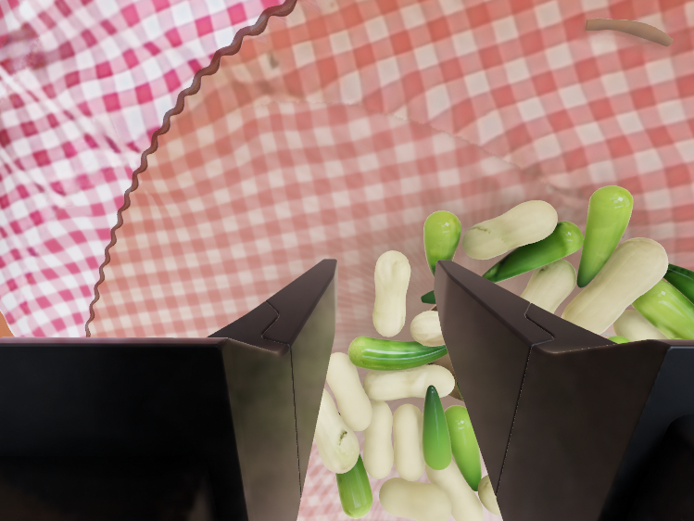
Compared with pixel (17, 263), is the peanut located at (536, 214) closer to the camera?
yes
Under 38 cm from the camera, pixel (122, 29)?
yes
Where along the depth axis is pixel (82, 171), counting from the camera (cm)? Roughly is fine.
20 cm
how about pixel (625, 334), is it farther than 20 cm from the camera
no
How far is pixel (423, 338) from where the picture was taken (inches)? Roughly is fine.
6 in
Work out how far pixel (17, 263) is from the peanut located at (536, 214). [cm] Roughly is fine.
28 cm
